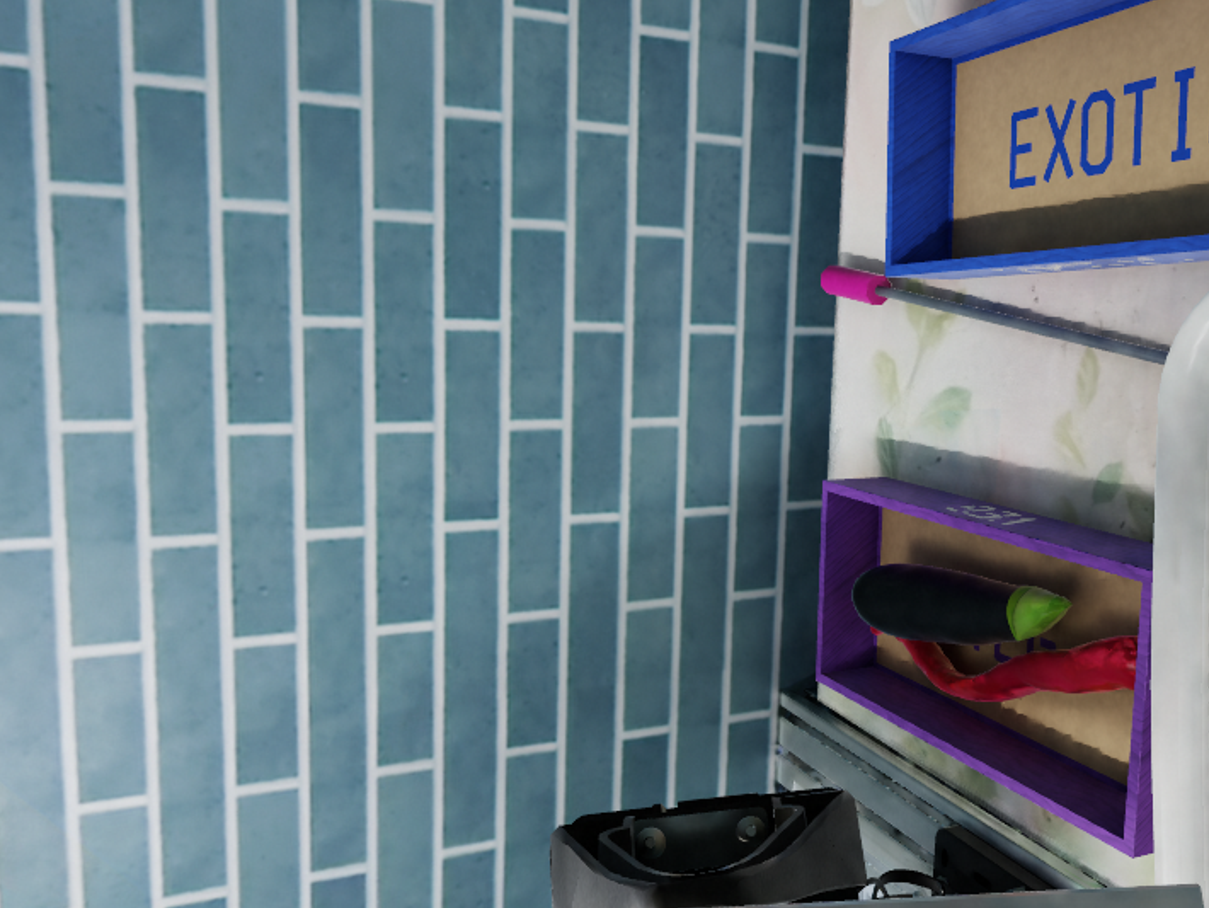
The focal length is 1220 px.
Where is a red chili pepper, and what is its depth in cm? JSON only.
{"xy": [1041, 672], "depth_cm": 59.6}
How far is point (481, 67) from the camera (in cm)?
72.8
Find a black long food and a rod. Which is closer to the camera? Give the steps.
Black long food: at (901, 614), depth ≈ 66.9 cm
Rod: at (876, 292), depth ≈ 74.4 cm
Comparison: 66.9 < 74.4
Closer: black long food
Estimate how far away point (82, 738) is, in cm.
68.3
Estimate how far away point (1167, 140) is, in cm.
54.0
